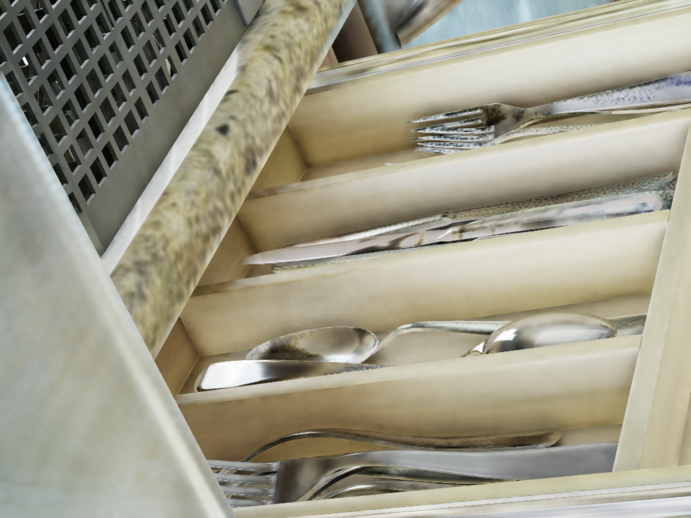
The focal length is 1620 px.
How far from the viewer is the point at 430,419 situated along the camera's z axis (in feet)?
2.29

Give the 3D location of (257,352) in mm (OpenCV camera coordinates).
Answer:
(-44, 46, 806)

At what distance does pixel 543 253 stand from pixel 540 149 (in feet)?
0.31

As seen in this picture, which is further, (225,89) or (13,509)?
(225,89)

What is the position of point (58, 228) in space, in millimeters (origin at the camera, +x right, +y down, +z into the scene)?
(-72, -8, 408)

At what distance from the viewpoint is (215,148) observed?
772 mm

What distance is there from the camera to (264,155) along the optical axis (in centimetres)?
81.2

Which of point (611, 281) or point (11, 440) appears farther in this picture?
point (611, 281)

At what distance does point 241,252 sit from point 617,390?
0.984ft

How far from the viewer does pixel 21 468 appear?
37.7 cm

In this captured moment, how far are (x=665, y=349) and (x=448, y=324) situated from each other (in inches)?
5.26

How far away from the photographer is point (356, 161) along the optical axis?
974 mm

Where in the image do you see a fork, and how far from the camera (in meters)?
[520, 439], 0.672 meters

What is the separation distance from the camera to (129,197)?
0.73 meters

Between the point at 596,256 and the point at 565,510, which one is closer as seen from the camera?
the point at 565,510

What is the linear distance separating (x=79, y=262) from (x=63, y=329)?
0.02 m

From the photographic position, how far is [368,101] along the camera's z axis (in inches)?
37.43

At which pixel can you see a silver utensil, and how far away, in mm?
(530, 461), 647 mm

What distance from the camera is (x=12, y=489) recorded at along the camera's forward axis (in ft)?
1.22
